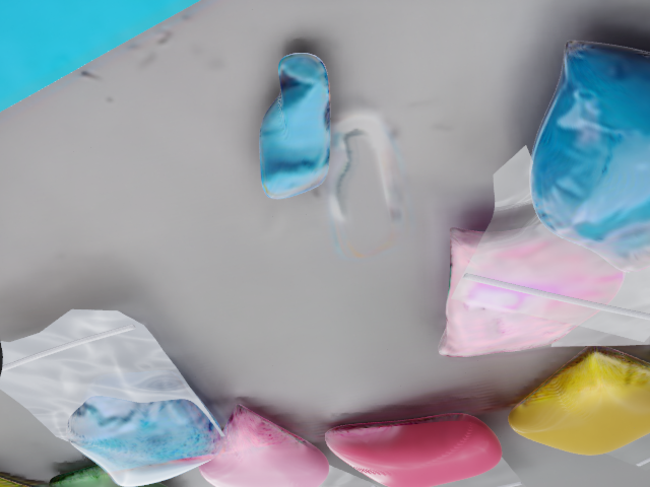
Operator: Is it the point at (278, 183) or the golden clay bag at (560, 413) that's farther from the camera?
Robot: golden clay bag at (560, 413)
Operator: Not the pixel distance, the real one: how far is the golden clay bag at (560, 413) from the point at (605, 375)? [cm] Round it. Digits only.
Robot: 3
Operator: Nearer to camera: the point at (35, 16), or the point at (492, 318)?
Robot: point at (35, 16)
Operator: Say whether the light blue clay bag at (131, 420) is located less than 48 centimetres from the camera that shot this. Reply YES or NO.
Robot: YES
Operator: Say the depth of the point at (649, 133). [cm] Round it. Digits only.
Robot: 19
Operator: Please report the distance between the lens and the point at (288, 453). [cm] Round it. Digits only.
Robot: 32
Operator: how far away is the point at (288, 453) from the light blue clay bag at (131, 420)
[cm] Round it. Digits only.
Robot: 6
